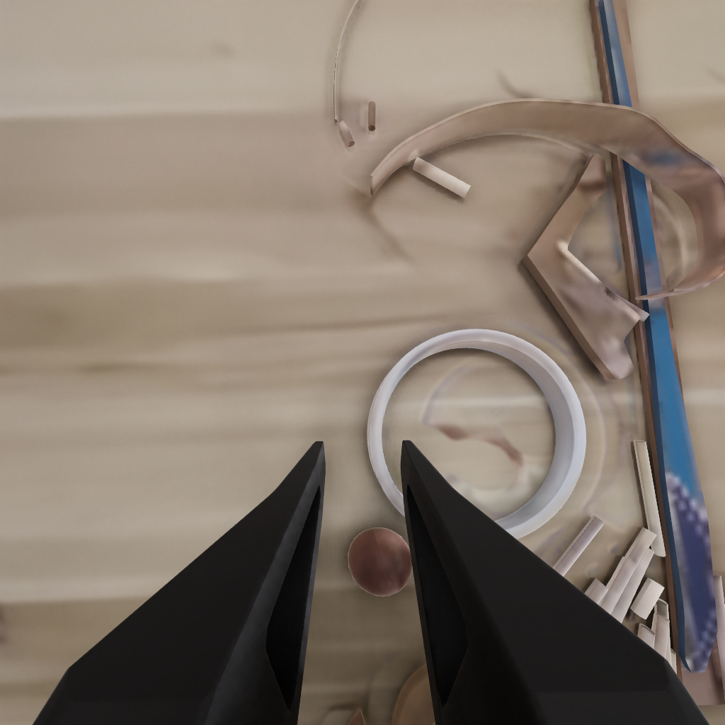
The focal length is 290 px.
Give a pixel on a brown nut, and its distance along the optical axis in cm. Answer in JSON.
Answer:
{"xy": [380, 573], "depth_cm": 11.2}

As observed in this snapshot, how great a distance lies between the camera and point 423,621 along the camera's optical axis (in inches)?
3.12

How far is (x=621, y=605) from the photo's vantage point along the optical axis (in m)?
0.13

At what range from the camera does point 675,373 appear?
5.13 inches

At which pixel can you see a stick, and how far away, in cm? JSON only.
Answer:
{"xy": [575, 545], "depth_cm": 12.8}

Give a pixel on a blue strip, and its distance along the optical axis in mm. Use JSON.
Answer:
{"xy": [675, 447], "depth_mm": 129}

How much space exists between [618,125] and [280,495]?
0.19m

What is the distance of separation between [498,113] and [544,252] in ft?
0.21

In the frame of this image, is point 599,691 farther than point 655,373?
No

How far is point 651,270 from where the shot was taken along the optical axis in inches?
5.20

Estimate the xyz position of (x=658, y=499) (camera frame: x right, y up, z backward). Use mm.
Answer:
(134, -62, -134)

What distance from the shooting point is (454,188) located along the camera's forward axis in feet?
0.45

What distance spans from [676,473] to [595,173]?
13.7cm

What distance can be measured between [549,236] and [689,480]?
0.12 meters

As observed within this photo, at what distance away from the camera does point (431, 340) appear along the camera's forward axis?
0.409ft

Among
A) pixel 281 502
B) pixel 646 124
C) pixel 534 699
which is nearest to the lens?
pixel 534 699

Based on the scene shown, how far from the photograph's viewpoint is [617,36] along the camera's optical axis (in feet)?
0.45

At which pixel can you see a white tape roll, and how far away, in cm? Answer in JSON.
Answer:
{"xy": [558, 404], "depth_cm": 13.0}

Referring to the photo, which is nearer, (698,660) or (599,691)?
(599,691)

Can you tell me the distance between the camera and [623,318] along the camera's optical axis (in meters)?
0.13

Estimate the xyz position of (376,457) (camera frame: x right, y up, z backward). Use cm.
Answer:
(0.6, -4.0, -12.3)
